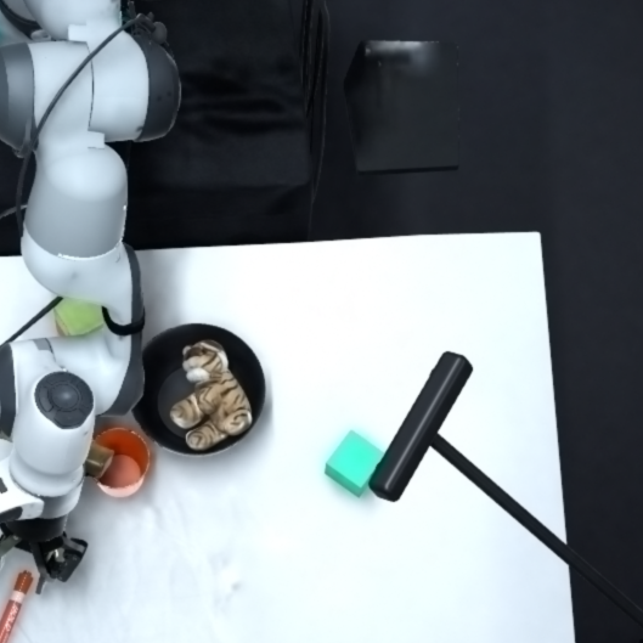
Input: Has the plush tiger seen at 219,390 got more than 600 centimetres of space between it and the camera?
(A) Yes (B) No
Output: B
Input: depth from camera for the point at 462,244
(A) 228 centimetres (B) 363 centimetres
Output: B
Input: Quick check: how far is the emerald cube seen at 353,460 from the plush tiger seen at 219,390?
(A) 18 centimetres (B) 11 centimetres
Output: A
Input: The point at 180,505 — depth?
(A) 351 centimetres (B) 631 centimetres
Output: A
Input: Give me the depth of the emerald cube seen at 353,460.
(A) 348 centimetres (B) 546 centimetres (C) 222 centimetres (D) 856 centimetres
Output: A
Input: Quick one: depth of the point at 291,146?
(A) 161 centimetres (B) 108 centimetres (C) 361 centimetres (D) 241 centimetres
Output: C
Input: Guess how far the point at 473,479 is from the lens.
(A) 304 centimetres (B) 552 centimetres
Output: A
